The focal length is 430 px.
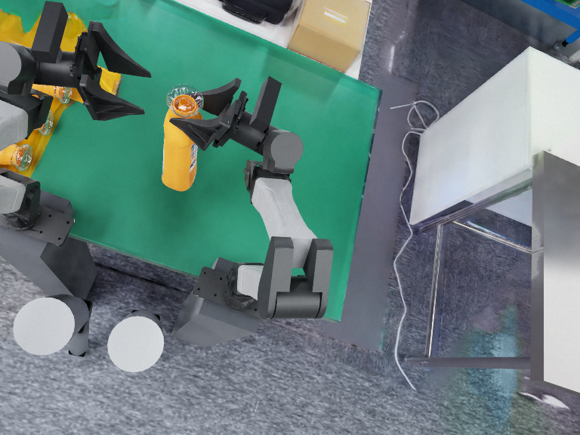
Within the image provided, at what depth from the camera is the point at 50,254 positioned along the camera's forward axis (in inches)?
36.89

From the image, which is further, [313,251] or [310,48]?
[310,48]

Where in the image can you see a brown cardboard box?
(322, 23)

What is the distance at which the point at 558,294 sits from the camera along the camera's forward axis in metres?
1.39

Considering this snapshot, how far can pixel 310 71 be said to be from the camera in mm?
1379

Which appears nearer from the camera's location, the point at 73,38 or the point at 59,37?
the point at 59,37

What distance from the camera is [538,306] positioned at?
136.7 centimetres

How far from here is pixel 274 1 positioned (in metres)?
1.32

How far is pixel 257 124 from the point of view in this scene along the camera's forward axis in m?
0.68

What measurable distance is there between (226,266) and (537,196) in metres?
1.14

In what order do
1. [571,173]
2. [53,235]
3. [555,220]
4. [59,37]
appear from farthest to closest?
[571,173] → [555,220] → [53,235] → [59,37]

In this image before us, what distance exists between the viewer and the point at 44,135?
1.03 m

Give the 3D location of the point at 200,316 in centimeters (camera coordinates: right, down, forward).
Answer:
(-21.0, 23.2, 98.0)

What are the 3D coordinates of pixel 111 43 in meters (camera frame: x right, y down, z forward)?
(-0.299, -0.290, 0.689)

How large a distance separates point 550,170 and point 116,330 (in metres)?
1.50

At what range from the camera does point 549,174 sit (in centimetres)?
155.0

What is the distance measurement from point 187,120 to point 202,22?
0.73 metres

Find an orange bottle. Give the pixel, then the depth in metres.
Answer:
(185,160), 0.838 metres

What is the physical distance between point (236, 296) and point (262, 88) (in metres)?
0.44
